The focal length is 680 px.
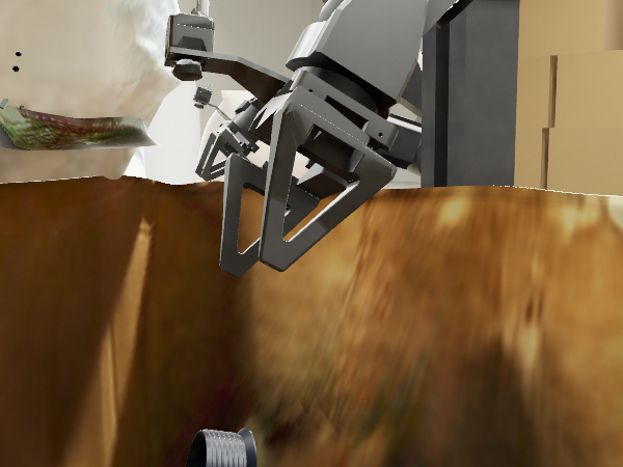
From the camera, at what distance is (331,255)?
0.53 m

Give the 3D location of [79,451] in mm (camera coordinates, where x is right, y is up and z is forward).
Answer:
(-200, -189, 584)

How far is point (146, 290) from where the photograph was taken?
1.993 ft

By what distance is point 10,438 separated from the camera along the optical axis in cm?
53.0

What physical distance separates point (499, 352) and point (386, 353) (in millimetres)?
90

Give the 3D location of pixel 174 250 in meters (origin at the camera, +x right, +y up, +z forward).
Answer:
(-0.120, -0.015, 0.596)

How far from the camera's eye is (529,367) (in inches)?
17.30

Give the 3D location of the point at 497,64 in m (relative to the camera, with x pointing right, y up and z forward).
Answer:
(0.257, 0.232, 0.929)

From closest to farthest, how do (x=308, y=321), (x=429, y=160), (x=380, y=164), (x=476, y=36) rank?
(x=380, y=164) < (x=308, y=321) < (x=476, y=36) < (x=429, y=160)

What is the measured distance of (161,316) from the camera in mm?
602

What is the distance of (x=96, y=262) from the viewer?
1.848 ft

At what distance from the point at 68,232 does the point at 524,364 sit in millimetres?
352

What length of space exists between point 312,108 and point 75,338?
1.108 ft

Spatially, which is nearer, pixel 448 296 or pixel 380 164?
pixel 380 164

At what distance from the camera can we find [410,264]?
1.611 ft

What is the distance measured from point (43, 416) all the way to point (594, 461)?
415 millimetres

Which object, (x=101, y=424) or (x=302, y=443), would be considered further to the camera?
(x=101, y=424)

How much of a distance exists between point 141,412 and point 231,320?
0.13m

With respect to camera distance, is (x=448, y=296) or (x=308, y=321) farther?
(x=308, y=321)

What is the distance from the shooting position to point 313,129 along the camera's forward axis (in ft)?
1.11

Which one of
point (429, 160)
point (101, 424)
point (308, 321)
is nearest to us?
point (308, 321)

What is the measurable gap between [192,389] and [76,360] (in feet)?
0.34

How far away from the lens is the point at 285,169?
0.33 meters
